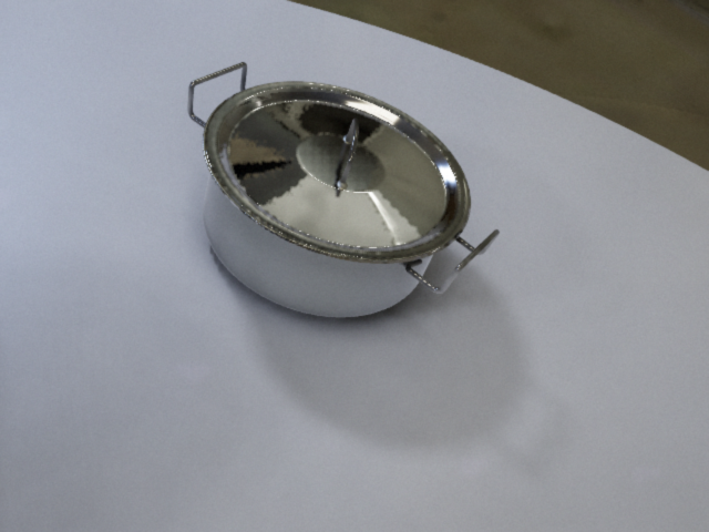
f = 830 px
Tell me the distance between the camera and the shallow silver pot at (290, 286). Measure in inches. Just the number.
11.2
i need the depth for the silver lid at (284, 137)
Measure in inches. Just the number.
11.9
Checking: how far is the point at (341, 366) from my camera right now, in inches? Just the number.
11.2
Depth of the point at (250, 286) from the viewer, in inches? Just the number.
11.5
